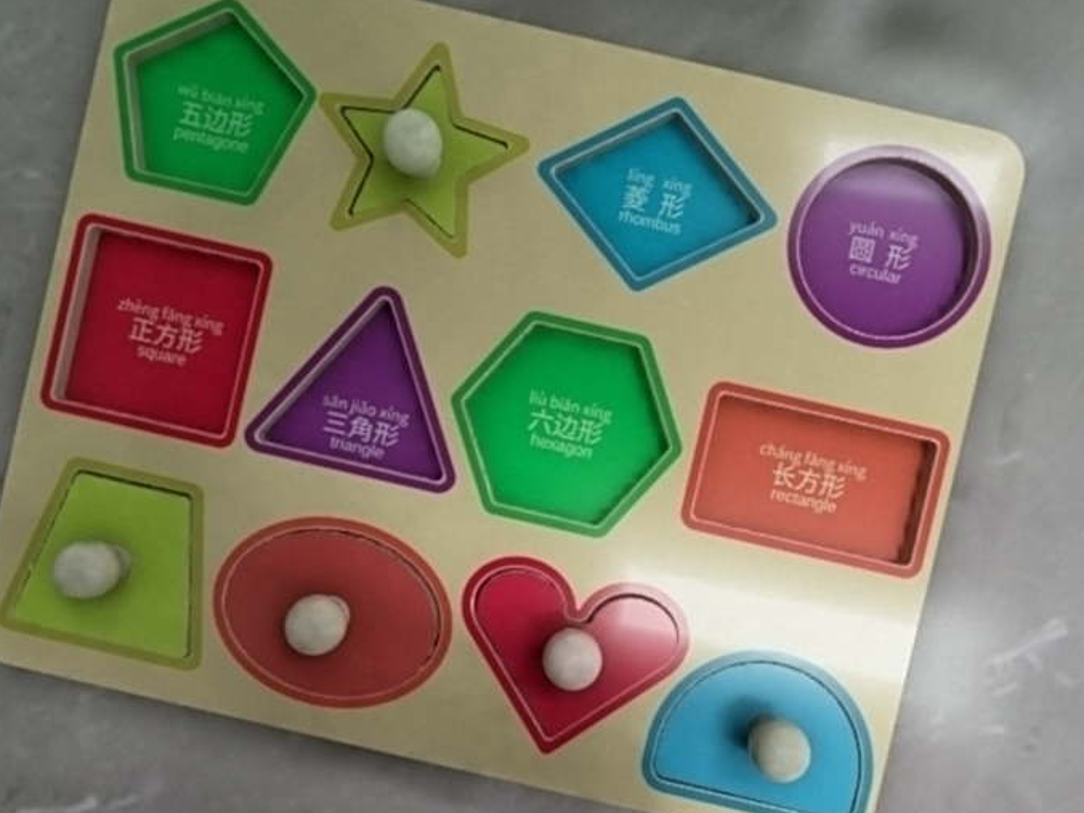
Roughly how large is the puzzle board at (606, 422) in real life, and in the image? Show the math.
Real span ≈ 22.6 cm
Opposite edges: (46, 293), (947, 501)
Apparent span = √((947 - 46)² + (501 - 293)²) = 925 px
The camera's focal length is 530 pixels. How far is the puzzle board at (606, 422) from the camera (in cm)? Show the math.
Depth = focal length · real span / apparent span = 530 · 22.6 / 925 = 12.9 cm
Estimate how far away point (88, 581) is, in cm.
11.7
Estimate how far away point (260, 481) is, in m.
0.129
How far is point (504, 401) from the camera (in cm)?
13.1
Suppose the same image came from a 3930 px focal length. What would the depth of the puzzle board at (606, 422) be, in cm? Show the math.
Depth = focal length · real span / apparent span = 3930 · 22.6 / 925 = 96.0 cm
